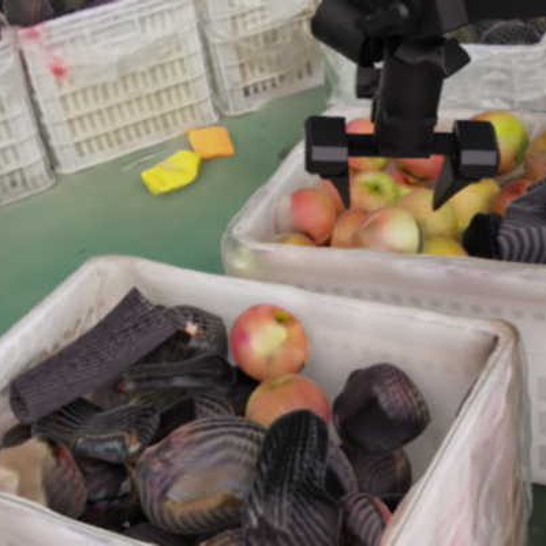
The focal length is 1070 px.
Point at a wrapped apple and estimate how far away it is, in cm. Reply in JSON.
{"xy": [168, 479], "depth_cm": 87.6}
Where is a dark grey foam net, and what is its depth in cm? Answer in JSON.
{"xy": [41, 392], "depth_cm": 97.7}
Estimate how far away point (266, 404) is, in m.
0.97
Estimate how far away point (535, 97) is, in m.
1.53
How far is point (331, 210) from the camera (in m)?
1.23
